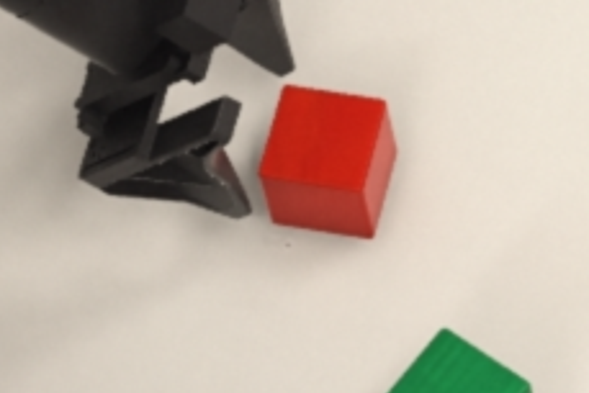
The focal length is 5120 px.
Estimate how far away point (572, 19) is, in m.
2.44
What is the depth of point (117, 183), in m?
2.32
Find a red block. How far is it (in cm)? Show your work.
Pixel: (335, 163)
Edges: (316, 231), (339, 92)
Size in pixels = sqrt((339 - 316)^2 + (231 - 92)^2) = 141 px
Actual size: about 6.7 cm
Distance from the camera = focal length * actual size / size in pixels = 5120 * 6.7 / 141 = 243.3 cm
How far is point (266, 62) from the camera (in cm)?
238.8
